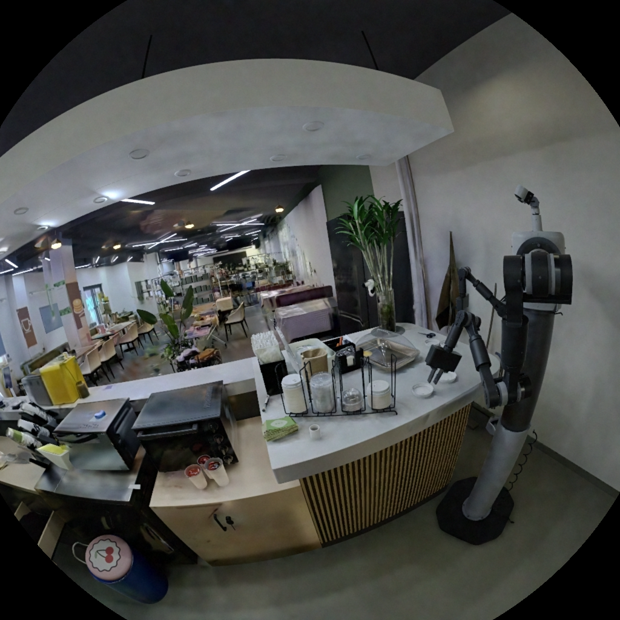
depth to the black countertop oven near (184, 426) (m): 0.91
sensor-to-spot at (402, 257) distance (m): 2.55
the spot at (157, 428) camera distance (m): 0.87
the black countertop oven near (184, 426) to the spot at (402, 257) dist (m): 2.52
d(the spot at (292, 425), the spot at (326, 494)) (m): 0.45
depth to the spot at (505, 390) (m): 0.56
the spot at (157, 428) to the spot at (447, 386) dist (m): 1.29
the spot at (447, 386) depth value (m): 0.93
